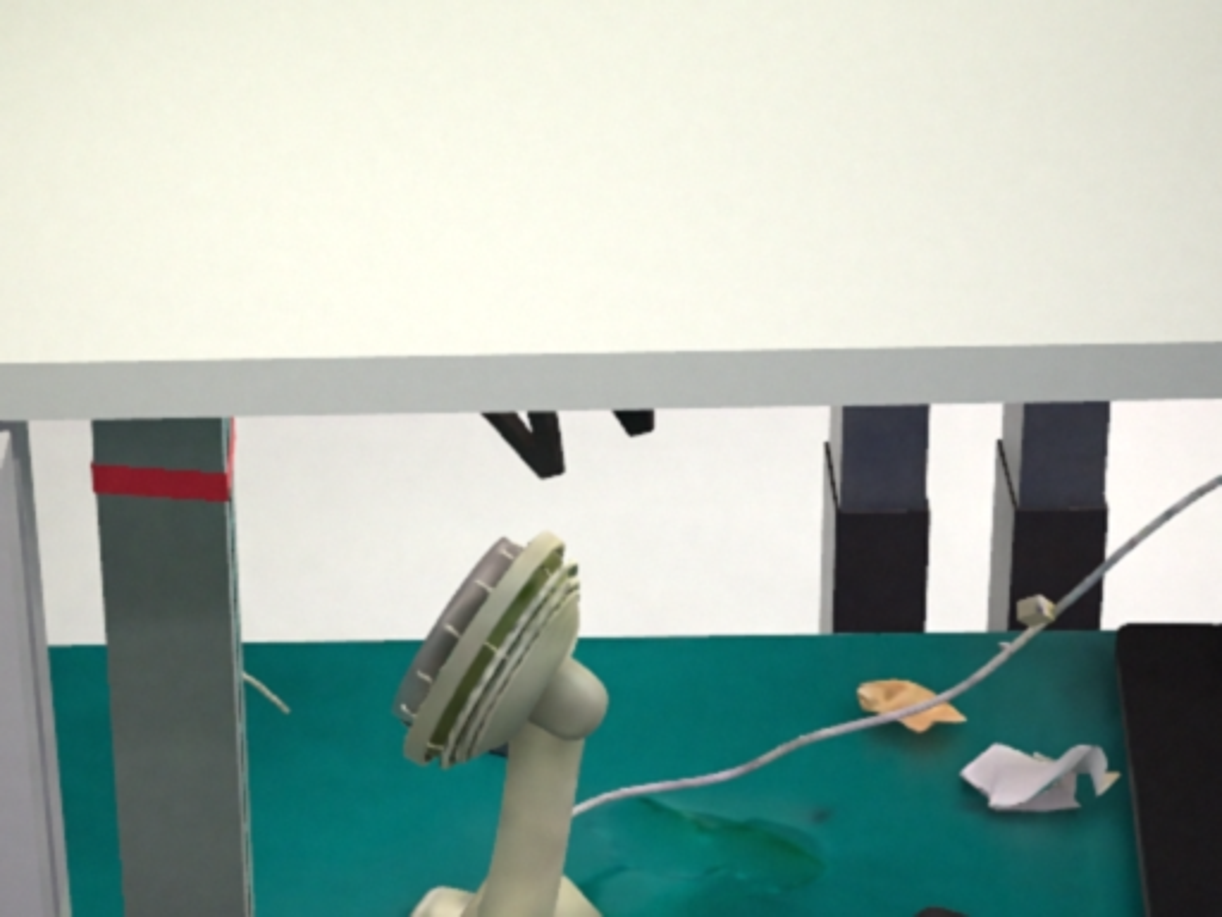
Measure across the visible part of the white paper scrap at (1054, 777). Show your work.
Real span ≈ 6.3 cm
Endpoints: (959, 775), (1114, 779)
Span in pixels = √((1114 − 959)² + (779 − 775)²) = 155 px
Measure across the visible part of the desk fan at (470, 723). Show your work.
Real span ≈ 7.3 cm
Endpoints: (400, 723), (600, 723)
Span in pixels = 600 − 400 = 200 px
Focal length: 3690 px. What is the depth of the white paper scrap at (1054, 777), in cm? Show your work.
Depth = focal length × real span / span in pixels = 3690 × 6.3 / 155 = 150.0 cm
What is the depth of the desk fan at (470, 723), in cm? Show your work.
Depth = focal length × real span / span in pixels = 3690 × 7.3 / 200 = 134.7 cm
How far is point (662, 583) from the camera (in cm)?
305.6
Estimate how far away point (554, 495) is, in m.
3.190
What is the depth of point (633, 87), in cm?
79.5
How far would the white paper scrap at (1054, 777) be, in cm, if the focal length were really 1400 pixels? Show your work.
Depth = focal length × real span / span in pixels = 1400 × 6.3 / 155 = 56.9 cm
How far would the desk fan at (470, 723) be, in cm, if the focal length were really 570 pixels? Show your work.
Depth = focal length × real span / span in pixels = 570 × 7.3 / 200 = 20.8 cm
